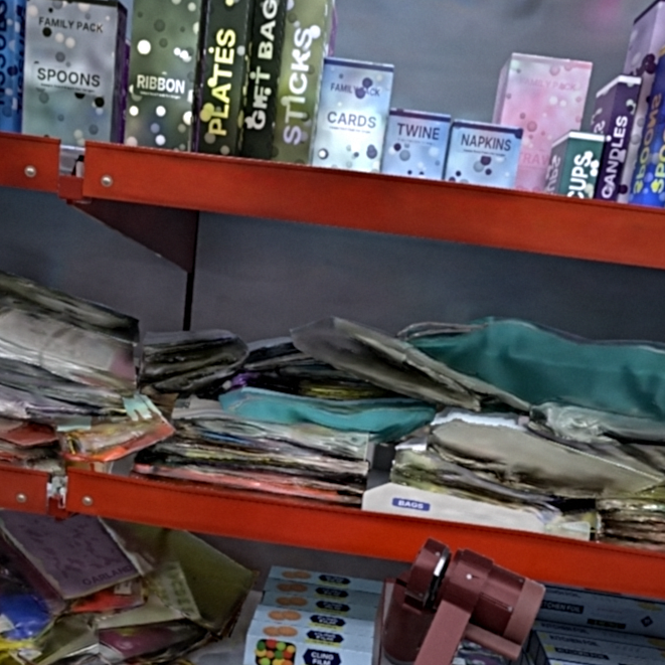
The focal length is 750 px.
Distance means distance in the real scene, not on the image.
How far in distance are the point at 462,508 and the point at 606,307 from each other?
591mm

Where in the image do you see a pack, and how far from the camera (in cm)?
(657, 16), 78.9 cm

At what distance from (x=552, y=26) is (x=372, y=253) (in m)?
0.424

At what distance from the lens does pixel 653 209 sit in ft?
2.342

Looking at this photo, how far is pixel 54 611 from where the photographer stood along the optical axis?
0.974 m

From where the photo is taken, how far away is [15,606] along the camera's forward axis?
99.1 centimetres

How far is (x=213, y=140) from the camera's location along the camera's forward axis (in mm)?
762

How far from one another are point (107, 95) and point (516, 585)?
0.606m

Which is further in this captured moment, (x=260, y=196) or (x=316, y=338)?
(x=316, y=338)

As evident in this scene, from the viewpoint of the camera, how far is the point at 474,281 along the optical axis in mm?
1245

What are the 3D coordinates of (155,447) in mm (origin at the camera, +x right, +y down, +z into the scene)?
(-203, 133, 849)

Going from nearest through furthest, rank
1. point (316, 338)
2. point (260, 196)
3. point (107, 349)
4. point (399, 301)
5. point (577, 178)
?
point (260, 196)
point (577, 178)
point (316, 338)
point (107, 349)
point (399, 301)

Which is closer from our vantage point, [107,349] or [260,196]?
[260,196]

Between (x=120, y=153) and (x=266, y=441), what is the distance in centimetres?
33.6

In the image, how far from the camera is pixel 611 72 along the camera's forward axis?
1208 millimetres

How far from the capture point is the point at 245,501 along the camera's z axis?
2.512 feet

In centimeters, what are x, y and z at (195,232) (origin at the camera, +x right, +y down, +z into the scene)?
(-22.4, -15.7, 125.6)

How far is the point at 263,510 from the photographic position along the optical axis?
0.766 m
